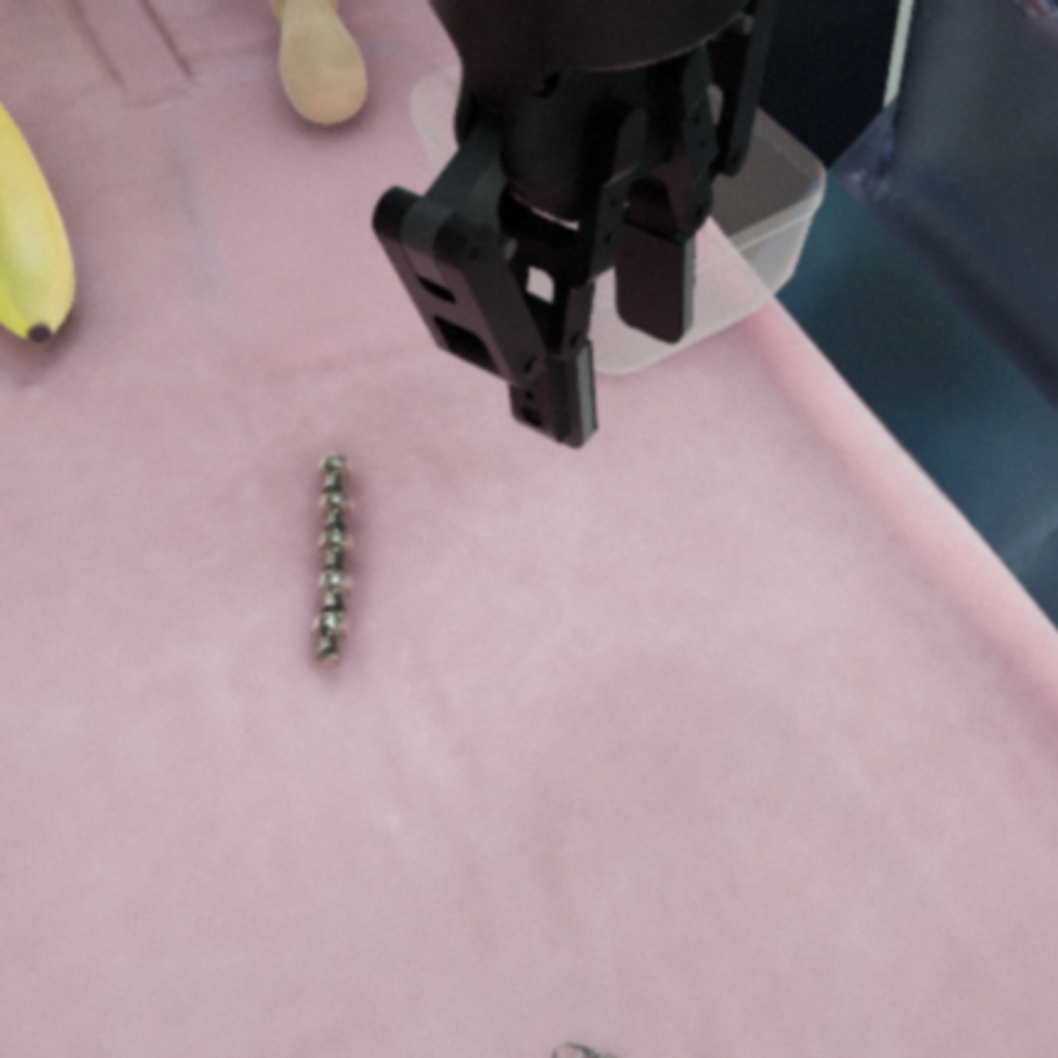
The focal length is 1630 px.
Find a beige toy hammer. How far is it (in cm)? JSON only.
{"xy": [334, 67], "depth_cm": 65.0}
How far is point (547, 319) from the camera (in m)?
0.396
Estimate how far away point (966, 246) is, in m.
0.823
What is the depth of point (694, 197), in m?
0.425
